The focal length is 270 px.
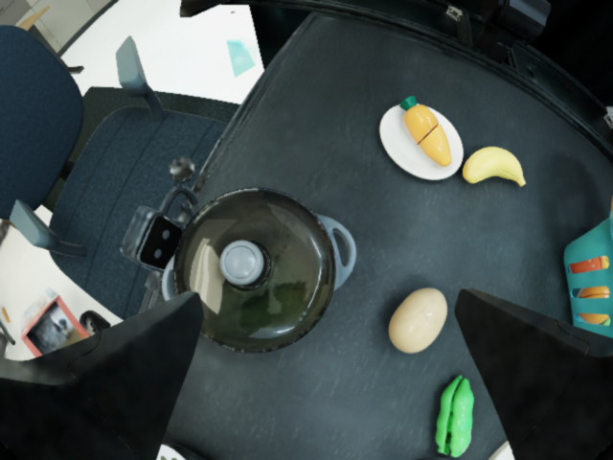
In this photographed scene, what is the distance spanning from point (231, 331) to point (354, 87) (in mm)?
290

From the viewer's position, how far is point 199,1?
324 millimetres

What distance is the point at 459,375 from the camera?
20.2 centimetres

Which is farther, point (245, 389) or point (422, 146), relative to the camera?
point (422, 146)

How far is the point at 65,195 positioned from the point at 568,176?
1.13 m

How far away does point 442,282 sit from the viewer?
0.743ft

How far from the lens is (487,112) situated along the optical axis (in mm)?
281

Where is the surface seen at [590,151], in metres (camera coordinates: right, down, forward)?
(0.524, -0.144, 0.272)

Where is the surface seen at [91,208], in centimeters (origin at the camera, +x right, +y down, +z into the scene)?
(-55.2, -5.5, 52.6)

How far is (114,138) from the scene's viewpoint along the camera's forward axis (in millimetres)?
581

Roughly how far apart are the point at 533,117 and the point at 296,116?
0.37 meters

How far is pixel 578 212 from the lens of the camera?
0.800ft

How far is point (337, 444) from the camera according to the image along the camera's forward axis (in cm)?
18.8

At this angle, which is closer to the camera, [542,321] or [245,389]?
[542,321]

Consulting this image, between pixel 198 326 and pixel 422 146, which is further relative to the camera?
pixel 422 146

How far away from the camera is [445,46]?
31.1cm

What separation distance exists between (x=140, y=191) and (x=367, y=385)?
23.47 inches
